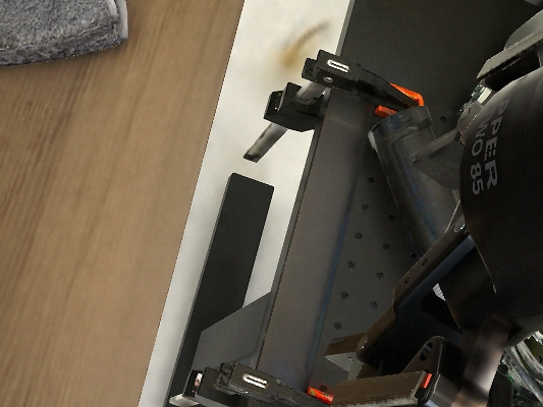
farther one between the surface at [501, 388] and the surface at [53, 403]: The surface at [53, 403]
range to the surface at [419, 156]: 39 centimetres
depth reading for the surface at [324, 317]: 75 centimetres
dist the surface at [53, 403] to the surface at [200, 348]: 69 centimetres
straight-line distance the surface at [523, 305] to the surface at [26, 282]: 52 centimetres
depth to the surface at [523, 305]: 26 centimetres
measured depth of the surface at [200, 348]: 137 centimetres
